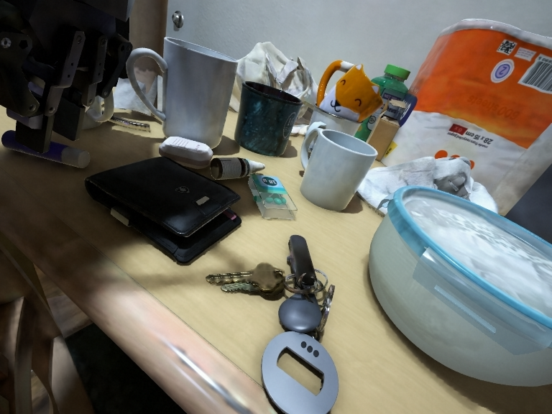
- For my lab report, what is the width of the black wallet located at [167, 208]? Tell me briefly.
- It measures about 5 in.
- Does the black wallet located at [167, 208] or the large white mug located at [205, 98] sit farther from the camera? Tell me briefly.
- I think the large white mug.
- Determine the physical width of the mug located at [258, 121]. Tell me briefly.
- 4 in, roughly.
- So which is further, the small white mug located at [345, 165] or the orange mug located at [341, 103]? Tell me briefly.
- The farther one is the orange mug.
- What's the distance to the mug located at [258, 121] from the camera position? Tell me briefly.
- It's about 15 in away.
